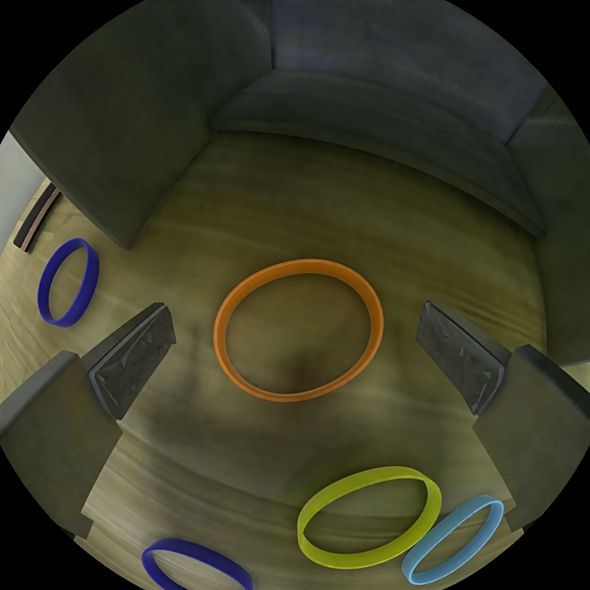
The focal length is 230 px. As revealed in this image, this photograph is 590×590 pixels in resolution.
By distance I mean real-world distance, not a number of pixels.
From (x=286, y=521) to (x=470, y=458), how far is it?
10.2 cm

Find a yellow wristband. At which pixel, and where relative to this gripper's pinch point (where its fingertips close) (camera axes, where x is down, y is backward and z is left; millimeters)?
(337, 492), offset (71, 4, -17)

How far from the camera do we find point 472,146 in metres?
0.133

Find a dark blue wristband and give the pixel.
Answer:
[82, 295]

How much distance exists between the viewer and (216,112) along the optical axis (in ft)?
0.433

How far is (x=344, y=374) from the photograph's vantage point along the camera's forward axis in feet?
0.304

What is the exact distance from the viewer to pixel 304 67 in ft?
0.568

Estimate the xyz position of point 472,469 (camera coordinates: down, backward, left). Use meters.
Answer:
(0.099, -0.073, -0.100)

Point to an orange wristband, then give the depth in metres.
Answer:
(219, 347), 0.086 metres

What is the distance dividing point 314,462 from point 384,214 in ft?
0.442

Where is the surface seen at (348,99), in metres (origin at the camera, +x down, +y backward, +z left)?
(-0.167, -0.141, -0.046)

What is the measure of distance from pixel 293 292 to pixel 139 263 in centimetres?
9.1

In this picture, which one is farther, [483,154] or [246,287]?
[483,154]

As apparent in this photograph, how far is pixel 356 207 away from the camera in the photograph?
12.3cm

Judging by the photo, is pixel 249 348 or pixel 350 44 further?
pixel 350 44

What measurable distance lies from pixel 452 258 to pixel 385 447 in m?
0.111

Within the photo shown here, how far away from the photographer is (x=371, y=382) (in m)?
0.092

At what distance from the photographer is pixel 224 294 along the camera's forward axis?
0.343 ft

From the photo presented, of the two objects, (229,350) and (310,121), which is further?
(310,121)

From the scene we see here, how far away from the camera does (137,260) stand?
111 millimetres
